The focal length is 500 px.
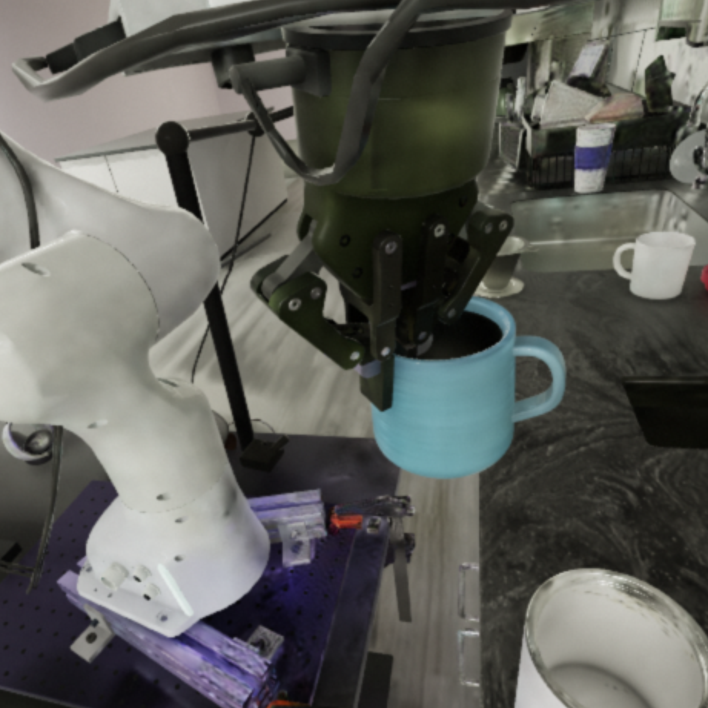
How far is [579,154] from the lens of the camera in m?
1.379

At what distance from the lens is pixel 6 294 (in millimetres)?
307

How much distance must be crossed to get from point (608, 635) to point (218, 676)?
34.7 cm

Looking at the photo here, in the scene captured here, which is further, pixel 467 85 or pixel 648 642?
pixel 648 642

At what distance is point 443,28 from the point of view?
0.149 m

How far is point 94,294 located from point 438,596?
4.278 ft

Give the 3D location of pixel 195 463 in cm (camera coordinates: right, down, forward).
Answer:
(-14.6, 10.0, 45.2)

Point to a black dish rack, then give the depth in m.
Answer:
[549,132], 1.438 m

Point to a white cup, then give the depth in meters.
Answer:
(598, 157), 1.359 meters

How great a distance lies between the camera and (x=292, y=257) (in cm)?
20.4

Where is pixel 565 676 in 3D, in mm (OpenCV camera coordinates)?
(146, 224, 352)

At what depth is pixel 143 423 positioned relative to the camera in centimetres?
39.8

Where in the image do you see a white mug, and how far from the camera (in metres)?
(662, 258), 0.822 metres

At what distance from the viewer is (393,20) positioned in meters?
0.078

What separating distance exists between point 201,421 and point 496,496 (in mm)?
314

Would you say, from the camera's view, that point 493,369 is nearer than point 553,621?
Yes

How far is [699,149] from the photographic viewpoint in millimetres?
1237

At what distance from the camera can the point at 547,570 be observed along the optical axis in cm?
45.7

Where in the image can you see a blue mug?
(444, 429)

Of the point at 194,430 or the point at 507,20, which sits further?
the point at 194,430

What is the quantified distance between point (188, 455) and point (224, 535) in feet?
0.364
